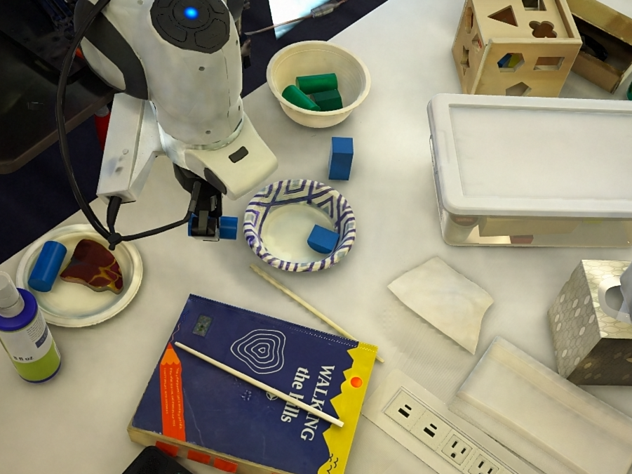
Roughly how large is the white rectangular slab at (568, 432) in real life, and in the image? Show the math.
Actual size ≈ 21.8 cm
Edges: (473, 369), (627, 472)
Size in the image = sqrt((627 - 473)^2 + (472 - 369)^2) = 185 px
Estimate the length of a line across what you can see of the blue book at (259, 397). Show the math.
Actual size ≈ 24.1 cm
Edges: (154, 368), (356, 425)
Size in the image = sqrt((356 - 154)^2 + (425 - 368)^2) = 210 px
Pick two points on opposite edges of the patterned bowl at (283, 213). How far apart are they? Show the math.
Actual size ≈ 15.0 cm
Edges: (242, 225), (355, 225)
Size in the image = 355 - 242 = 113 px
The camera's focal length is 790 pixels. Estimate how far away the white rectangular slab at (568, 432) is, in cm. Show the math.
Depth = focal length * actual size / size in the image = 790 * 21.8 / 185 = 93.1 cm
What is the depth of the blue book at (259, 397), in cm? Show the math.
Depth = focal length * actual size / size in the image = 790 * 24.1 / 210 = 90.7 cm
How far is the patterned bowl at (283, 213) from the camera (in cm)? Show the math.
Depth = focal length * actual size / size in the image = 790 * 15.0 / 113 = 104.9 cm
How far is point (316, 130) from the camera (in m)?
1.190
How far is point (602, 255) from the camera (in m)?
1.126
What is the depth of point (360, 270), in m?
1.064
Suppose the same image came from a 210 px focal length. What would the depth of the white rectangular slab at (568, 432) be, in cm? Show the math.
Depth = focal length * actual size / size in the image = 210 * 21.8 / 185 = 24.7 cm
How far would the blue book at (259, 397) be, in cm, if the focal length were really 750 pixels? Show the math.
Depth = focal length * actual size / size in the image = 750 * 24.1 / 210 = 86.1 cm
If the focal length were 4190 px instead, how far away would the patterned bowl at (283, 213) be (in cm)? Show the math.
Depth = focal length * actual size / size in the image = 4190 * 15.0 / 113 = 556.2 cm
